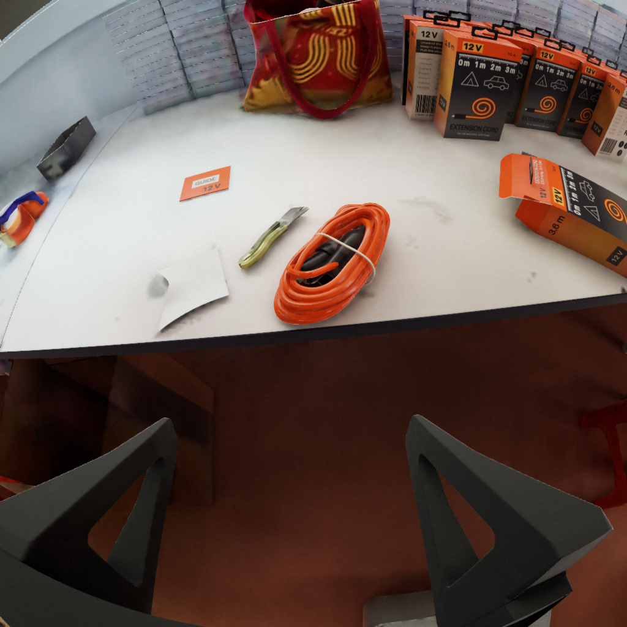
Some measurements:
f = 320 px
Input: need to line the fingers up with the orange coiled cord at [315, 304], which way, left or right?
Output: Right
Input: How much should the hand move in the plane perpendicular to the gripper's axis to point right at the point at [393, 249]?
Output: Right: 10.1 centimeters, up: 1.3 centimeters
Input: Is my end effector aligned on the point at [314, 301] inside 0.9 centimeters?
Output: No
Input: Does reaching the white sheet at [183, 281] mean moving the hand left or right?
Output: Left
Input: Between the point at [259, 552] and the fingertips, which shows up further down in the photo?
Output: The point at [259, 552]
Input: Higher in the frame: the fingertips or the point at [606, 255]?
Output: The point at [606, 255]
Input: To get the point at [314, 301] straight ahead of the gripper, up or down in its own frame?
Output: Down
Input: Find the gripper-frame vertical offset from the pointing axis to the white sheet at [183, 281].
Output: Down: 1.8 centimeters
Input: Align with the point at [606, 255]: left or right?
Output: Right
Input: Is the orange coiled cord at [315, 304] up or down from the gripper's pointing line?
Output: Down
